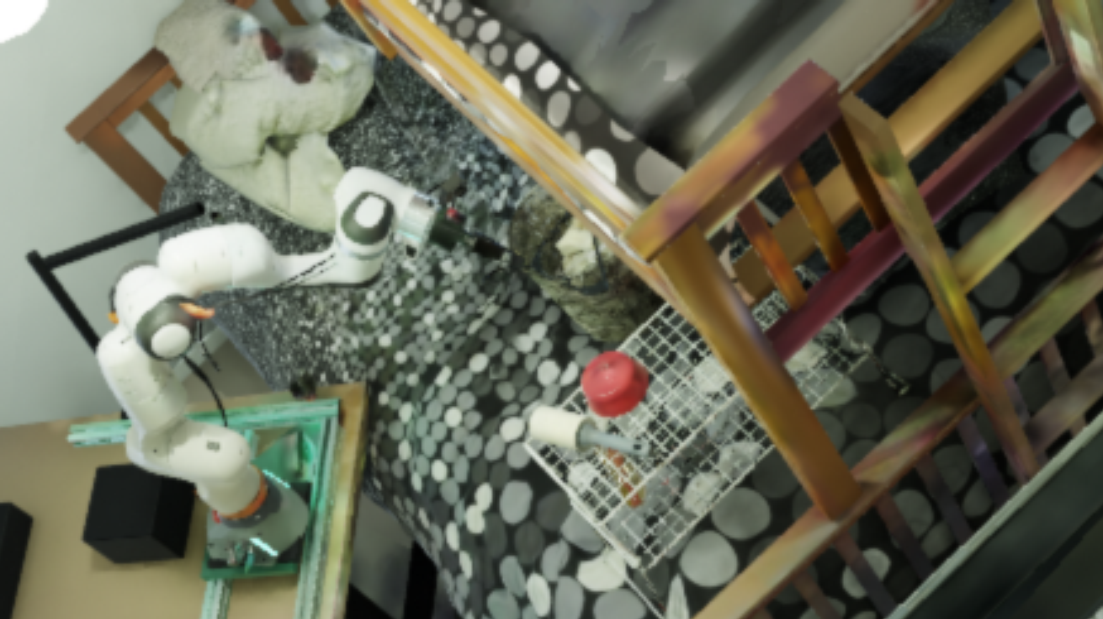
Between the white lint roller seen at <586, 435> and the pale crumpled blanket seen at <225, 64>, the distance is 1.54 m.
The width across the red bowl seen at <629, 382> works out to 0.11 m.
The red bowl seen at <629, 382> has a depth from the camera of 3.43 m.
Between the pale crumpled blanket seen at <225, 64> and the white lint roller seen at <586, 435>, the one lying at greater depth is the pale crumpled blanket.
